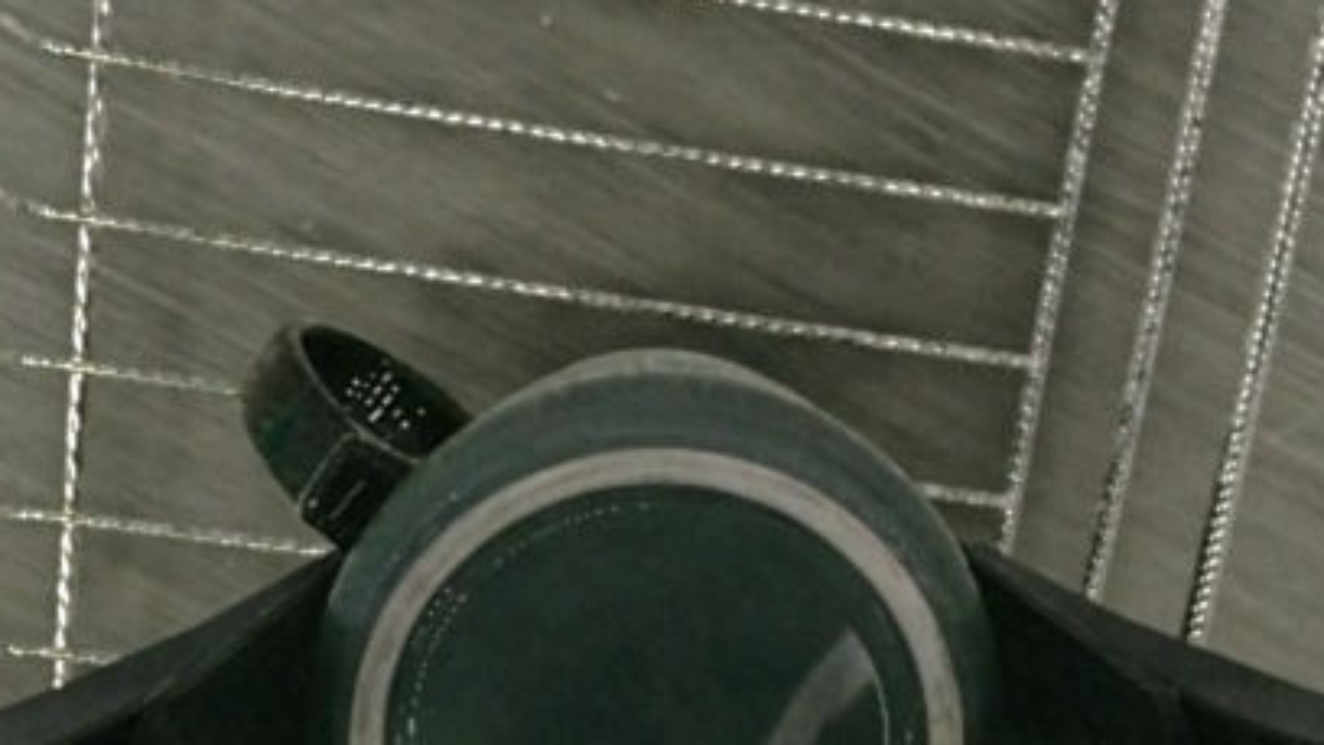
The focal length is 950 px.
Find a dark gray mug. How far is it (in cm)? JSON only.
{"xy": [538, 704], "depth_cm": 11.0}
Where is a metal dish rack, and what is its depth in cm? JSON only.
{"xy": [1254, 359], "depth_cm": 13.9}
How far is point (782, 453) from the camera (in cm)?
10.6
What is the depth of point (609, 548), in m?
0.108
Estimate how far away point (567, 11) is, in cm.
21.1
